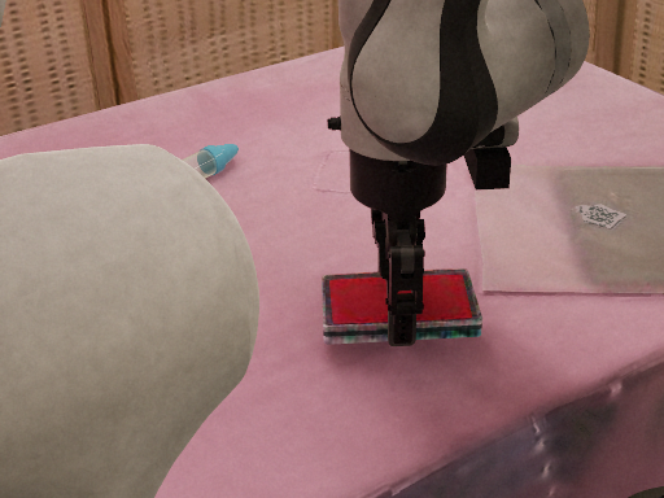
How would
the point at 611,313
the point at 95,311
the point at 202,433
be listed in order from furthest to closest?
the point at 611,313 → the point at 202,433 → the point at 95,311

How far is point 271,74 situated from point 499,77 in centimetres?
78.9

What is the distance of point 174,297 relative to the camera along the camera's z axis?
339 millimetres

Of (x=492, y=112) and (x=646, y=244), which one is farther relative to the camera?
(x=646, y=244)

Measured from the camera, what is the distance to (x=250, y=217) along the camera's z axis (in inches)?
43.40

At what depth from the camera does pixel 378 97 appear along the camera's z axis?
65.5 centimetres

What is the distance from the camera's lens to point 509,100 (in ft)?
2.200

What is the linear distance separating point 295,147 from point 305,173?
6.4cm

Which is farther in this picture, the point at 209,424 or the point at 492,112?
the point at 209,424

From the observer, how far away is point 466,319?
2.906 ft

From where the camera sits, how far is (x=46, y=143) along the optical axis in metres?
1.254

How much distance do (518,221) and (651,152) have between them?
226 mm

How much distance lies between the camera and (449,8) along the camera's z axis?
0.617 m

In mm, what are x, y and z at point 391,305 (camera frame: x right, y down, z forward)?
(45, 43, 835)

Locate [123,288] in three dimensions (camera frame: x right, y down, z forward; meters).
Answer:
(-0.062, 0.012, 0.328)

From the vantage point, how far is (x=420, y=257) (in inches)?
32.07

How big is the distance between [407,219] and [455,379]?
13.9 centimetres

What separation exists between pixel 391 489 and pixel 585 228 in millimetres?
382

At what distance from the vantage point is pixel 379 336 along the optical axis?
88.8 cm

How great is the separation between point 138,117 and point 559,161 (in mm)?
494

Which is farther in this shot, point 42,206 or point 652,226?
point 652,226

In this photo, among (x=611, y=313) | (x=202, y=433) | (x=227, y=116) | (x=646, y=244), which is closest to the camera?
(x=202, y=433)

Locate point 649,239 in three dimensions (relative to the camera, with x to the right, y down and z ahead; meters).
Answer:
(0.295, -0.009, 1.026)
